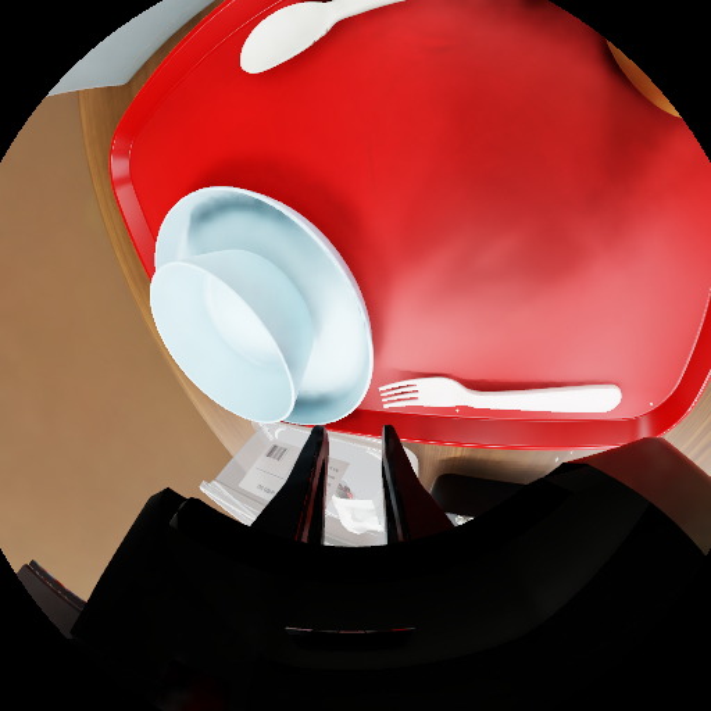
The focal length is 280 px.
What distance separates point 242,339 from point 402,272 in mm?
137

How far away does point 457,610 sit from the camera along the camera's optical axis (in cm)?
1.4

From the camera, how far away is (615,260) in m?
0.082

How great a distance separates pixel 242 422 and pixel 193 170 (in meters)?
0.304

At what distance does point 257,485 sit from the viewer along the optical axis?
0.691 feet

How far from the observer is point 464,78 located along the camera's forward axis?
64 mm

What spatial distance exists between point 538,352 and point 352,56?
0.172 m

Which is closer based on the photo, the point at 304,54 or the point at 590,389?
the point at 304,54

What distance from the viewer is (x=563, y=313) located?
0.109 meters

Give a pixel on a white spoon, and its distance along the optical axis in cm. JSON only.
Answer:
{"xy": [264, 53], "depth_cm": 7.2}

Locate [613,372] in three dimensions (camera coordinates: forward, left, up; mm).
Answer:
(112, -149, -10)

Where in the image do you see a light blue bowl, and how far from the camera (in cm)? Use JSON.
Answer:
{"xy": [210, 306], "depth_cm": 19.4}

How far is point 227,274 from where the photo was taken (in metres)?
0.114

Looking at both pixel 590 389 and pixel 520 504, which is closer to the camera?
pixel 520 504

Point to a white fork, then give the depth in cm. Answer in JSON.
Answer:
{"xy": [597, 393], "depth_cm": 11.9}

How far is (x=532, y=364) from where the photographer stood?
13.4 centimetres

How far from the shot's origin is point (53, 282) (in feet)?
0.547

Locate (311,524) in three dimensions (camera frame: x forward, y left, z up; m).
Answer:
(0.095, 0.017, -0.066)

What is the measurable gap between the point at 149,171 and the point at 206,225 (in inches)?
3.32

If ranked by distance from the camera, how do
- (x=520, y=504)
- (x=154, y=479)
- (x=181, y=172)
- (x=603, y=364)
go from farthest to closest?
(x=154, y=479)
(x=181, y=172)
(x=603, y=364)
(x=520, y=504)
